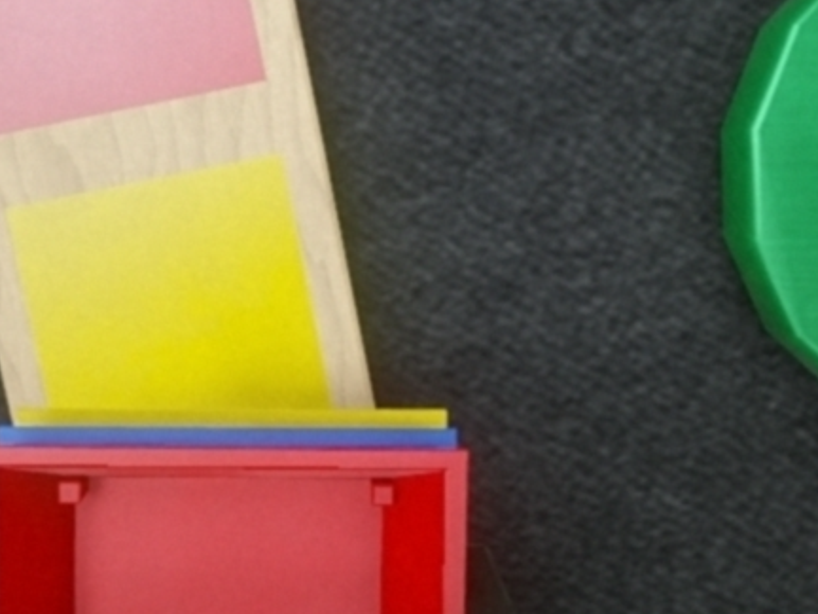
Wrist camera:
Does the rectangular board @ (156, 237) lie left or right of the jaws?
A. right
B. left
B.
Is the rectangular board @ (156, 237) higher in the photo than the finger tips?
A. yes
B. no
A.
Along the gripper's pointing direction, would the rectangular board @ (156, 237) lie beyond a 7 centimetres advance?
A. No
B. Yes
A.
